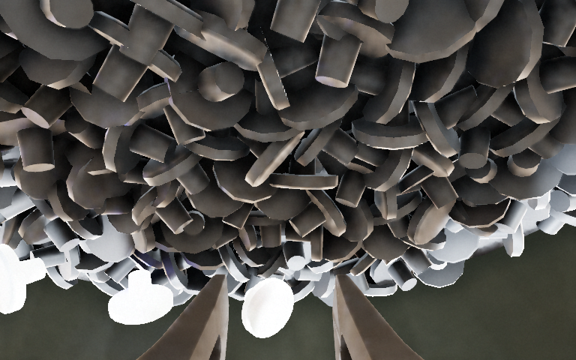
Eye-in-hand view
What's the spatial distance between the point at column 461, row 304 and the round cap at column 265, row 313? 6.0 cm
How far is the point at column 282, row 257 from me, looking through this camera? 11.8 cm
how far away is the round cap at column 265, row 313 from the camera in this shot 10.7 cm
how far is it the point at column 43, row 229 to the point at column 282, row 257 6.2 cm
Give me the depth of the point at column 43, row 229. 10.3 cm
